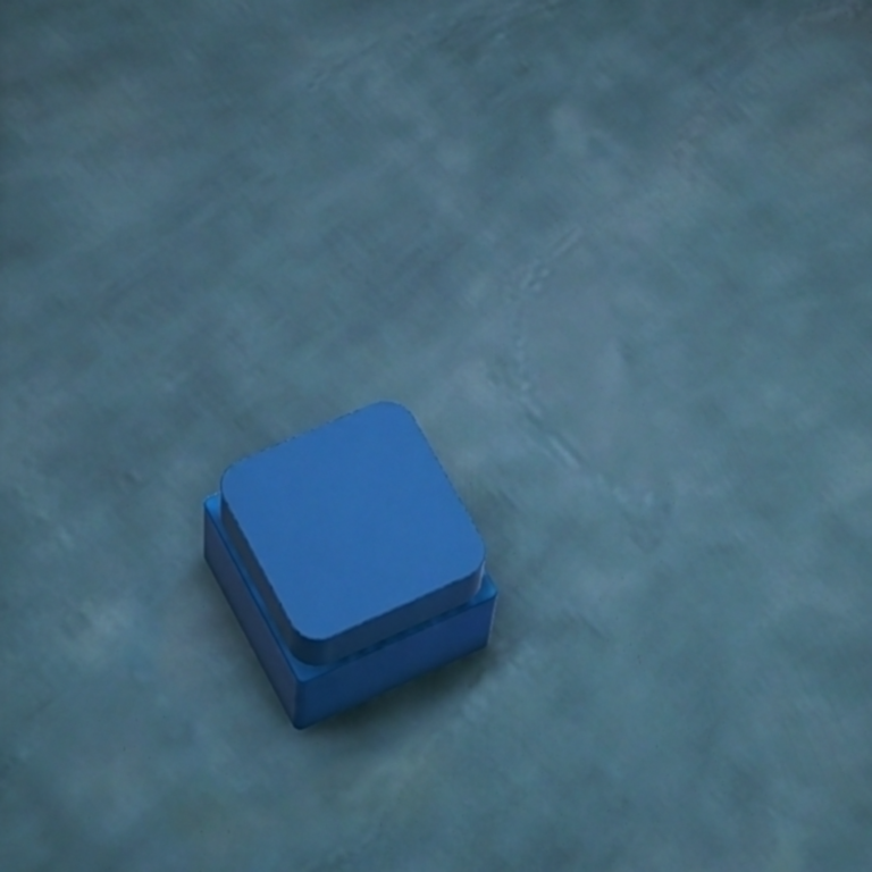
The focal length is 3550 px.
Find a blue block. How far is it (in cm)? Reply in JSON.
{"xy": [382, 521], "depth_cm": 97.7}
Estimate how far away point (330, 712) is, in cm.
100.5
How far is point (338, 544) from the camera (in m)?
0.973
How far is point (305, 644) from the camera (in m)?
0.964
